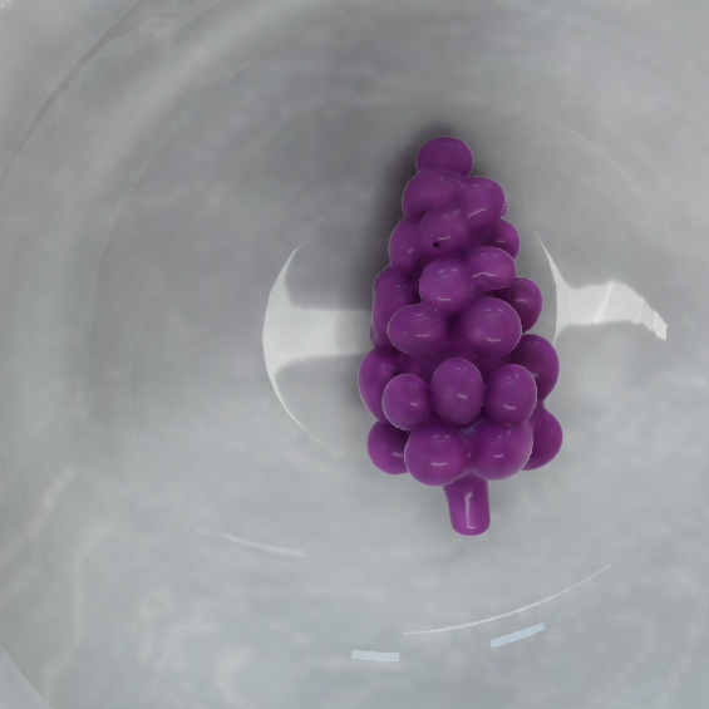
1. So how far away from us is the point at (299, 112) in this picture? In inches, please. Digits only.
7.4
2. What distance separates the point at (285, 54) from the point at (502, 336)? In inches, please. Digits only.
2.7
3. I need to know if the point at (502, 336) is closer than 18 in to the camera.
yes
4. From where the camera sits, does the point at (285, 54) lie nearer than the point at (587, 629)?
yes
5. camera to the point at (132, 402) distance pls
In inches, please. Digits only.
7.8
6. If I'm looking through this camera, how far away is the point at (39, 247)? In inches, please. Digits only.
5.9
